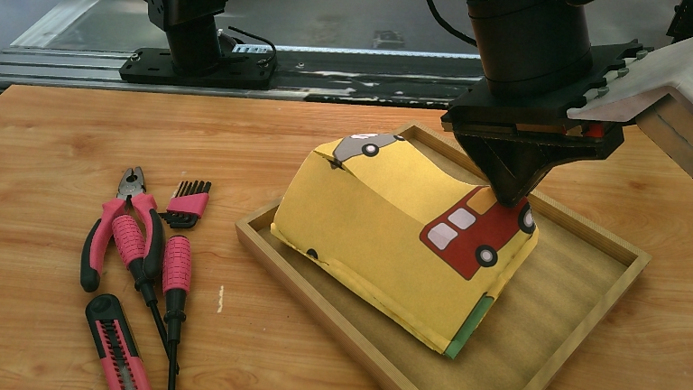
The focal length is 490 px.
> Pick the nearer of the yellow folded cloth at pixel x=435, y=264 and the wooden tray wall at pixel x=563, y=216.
The yellow folded cloth.
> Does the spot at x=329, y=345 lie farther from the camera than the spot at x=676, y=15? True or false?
False.
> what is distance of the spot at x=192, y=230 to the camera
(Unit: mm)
452 millimetres.
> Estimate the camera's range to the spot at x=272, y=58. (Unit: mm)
634 millimetres.
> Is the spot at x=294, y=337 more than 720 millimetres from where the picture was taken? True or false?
False.
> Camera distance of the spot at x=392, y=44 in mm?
711 millimetres.
